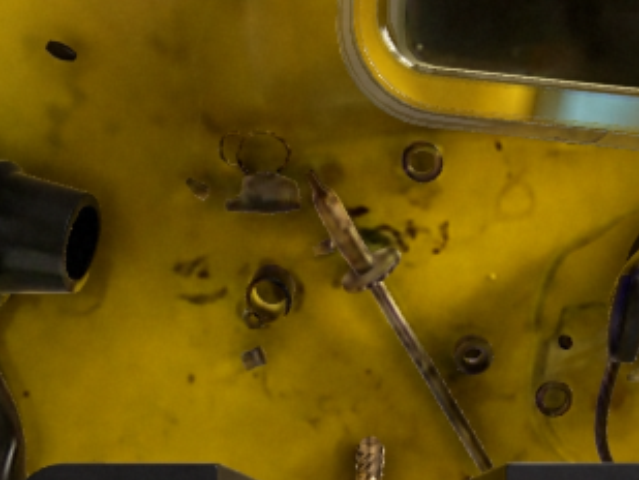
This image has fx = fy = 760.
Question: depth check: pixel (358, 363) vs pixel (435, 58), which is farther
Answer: Pixel (358, 363)

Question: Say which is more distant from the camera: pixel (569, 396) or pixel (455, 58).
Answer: Pixel (569, 396)

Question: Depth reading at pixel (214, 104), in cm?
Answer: 20.5 cm

